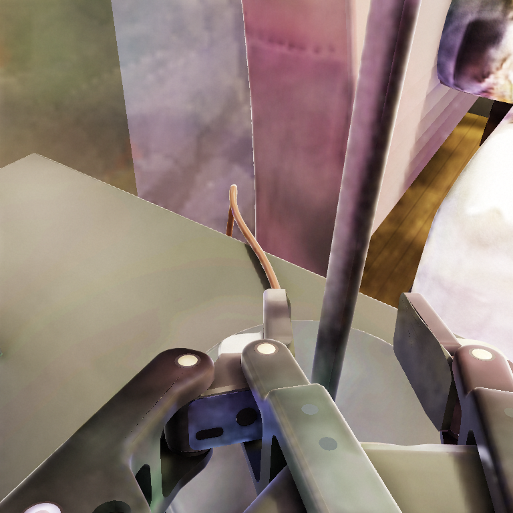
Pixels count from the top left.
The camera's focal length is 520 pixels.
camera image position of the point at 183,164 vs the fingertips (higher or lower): Higher
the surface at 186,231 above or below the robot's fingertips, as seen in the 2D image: Above
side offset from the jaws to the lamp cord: Left 1.8 cm
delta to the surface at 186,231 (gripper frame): Left 7.3 cm, down 2.3 cm, forward 17.1 cm
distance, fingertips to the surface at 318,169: 26.9 cm
